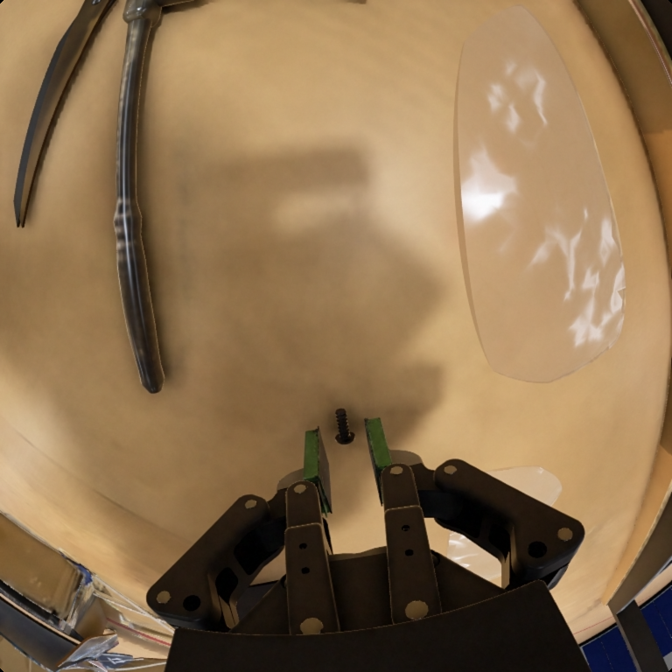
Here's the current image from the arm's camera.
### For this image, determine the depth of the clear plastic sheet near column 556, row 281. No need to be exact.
13 centimeters.

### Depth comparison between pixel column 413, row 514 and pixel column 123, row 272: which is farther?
Pixel column 123, row 272.

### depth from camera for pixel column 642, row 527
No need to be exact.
27 centimeters.

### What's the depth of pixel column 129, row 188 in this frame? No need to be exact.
11 centimeters.

